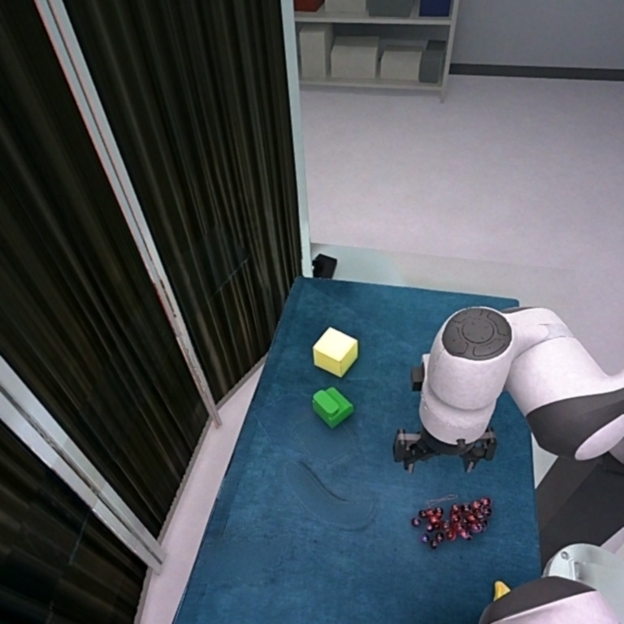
- What is the direct line distance between the green toy block at [324, 403] and the dark red grapes at [477, 522]? [centimetres] Roughly is fine. Use a full sentence.
- The direct distance between the green toy block at [324, 403] and the dark red grapes at [477, 522] works out to 36 centimeters.
- How far does the camera sit from the yellow cube at [329, 358]? [centimetres] Roughly is fine. Use a full sentence.
- The range from the camera to the yellow cube at [329, 358] is 114 centimeters.
- Where along the depth axis is the green toy block at [324, 403], counting from the camera? [centimetres] Roughly is fine. Use a full sentence.
- The estimated depth of the green toy block at [324, 403] from the camera is 106 centimeters.
- The point at [230, 464] is how far from the camera? [centimetres] Roughly is fine. Use a full sentence.
- The estimated depth of the point at [230, 464] from the camera is 104 centimeters.
- Check which of the point at [175, 237] and the point at [312, 585] is farther from the camera. Use a full sentence.
- Looking at the point at [175, 237] and the point at [312, 585], the one further back is the point at [175, 237].
- What depth would a depth sensor at the camera report for the dark red grapes at [477, 522]? [centimetres] Roughly is fine. Use a full sentence.
- The dark red grapes at [477, 522] appears at a camera distance of 91 centimeters.
- So how far away from us is the point at [257, 345] in this picture? [centimetres] Roughly is fine. Use a full sentence.
- From the lens, the point at [257, 345] is about 192 centimeters away.
- From the camera, how far is the point at [581, 488]? [centimetres] Roughly is fine. Use a full sentence.
- The camera sees the point at [581, 488] at a depth of 109 centimeters.
